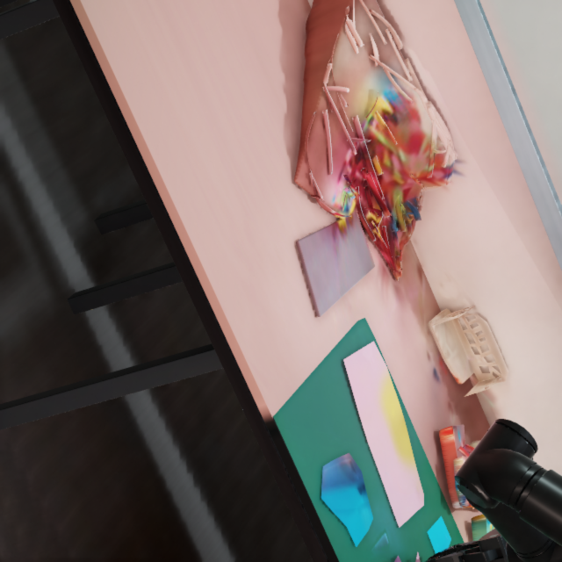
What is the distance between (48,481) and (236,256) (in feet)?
2.848

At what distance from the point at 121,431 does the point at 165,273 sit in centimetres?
36.6

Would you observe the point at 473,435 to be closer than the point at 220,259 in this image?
No

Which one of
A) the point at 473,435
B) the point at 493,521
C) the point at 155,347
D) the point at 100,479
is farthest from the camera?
the point at 155,347

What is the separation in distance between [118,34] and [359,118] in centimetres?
59.7

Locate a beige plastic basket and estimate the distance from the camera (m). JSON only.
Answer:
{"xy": [464, 360], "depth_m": 3.889}

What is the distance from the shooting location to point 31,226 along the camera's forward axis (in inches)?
163.64

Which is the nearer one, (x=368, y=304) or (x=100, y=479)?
(x=368, y=304)

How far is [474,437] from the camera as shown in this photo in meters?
3.881

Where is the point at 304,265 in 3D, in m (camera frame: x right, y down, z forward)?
(0.038, -0.025, 3.493)

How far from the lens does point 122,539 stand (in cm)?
415.2

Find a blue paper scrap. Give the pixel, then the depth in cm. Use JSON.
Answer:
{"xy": [440, 530], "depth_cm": 367.1}

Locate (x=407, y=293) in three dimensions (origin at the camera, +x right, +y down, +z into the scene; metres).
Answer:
(0.225, 0.023, 3.797)

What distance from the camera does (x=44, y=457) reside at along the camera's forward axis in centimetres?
400.9

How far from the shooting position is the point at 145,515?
4.236 metres

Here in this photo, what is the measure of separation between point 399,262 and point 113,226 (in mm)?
790

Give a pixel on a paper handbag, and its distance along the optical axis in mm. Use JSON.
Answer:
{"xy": [451, 446], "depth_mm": 3732}

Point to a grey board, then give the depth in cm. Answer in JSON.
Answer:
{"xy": [339, 245], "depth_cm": 360.6}

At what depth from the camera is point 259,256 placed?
339.2 cm

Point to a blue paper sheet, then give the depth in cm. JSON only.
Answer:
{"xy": [352, 513], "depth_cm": 343.0}

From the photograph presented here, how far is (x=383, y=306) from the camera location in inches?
145.99

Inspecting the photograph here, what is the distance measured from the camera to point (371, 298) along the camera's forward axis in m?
3.680
